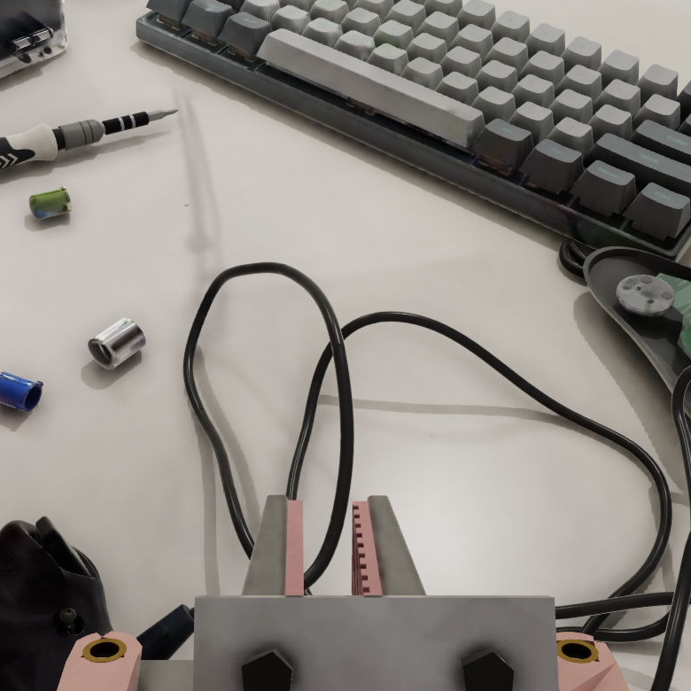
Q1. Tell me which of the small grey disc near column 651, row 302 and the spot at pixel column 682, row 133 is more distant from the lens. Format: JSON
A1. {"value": "spot at pixel column 682, row 133"}

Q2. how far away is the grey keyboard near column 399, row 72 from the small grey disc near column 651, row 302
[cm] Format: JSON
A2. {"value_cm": 17.4}

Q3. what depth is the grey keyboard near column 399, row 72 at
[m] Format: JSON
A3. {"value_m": 0.488}

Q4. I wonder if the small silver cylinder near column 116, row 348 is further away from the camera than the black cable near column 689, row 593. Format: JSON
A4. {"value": true}

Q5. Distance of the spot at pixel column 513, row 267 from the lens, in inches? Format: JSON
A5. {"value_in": 17.0}

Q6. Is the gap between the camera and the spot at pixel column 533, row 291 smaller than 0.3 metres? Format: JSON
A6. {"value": false}

